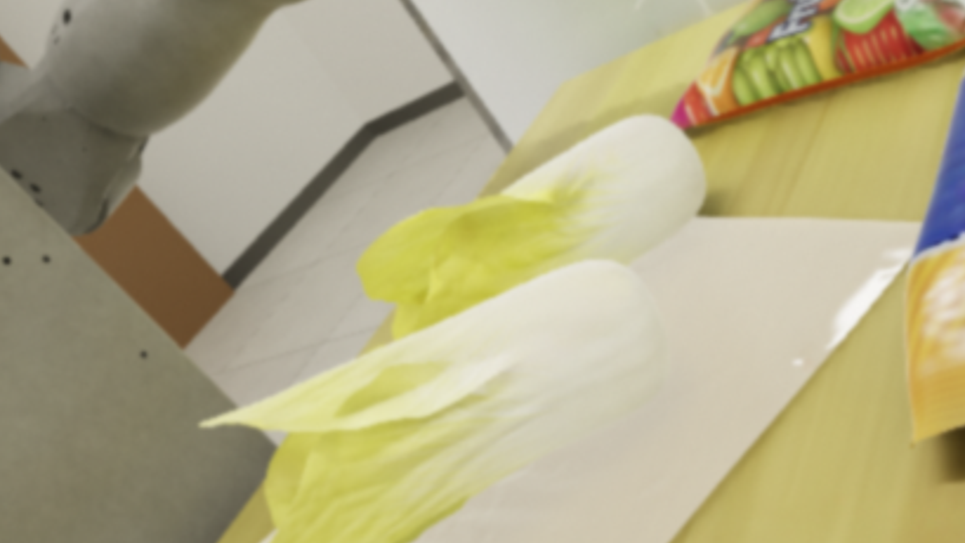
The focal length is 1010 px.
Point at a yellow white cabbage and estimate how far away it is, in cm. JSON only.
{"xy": [326, 501], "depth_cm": 37.6}
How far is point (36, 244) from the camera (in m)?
0.576
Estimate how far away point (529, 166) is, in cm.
78.4
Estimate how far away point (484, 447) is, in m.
0.399
